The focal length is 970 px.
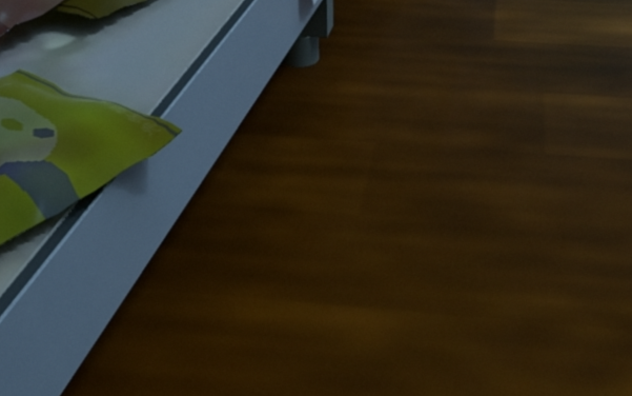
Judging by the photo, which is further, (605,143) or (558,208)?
(605,143)

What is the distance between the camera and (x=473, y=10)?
3.318 ft

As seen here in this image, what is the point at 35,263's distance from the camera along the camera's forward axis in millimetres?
356

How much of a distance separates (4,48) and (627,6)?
0.713 metres

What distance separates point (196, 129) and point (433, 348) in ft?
0.725

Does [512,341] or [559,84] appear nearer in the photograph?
[512,341]

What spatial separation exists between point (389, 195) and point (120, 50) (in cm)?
29.9

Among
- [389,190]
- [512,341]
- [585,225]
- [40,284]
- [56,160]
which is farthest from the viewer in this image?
[389,190]

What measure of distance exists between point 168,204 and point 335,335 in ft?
0.646

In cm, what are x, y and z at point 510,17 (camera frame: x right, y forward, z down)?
(20.1, 99.4, -18.6)

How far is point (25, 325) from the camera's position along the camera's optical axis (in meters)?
0.345

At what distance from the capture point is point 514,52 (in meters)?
0.930

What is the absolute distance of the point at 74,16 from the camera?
529 millimetres

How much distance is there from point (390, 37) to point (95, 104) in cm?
58.3

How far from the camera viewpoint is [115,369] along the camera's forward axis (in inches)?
23.55

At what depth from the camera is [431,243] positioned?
0.688 m

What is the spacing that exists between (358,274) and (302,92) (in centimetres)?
26.3

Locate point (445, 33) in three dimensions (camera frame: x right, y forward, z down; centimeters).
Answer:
(13.0, 96.8, -16.5)

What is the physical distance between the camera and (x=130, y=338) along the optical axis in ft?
2.034

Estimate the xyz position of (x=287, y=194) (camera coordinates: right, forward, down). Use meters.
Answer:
(-0.022, 0.746, -0.003)

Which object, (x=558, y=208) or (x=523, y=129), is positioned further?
(x=523, y=129)

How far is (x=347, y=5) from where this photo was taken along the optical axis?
3.376 ft

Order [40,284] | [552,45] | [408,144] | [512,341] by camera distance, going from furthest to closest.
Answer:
[552,45] → [408,144] → [512,341] → [40,284]
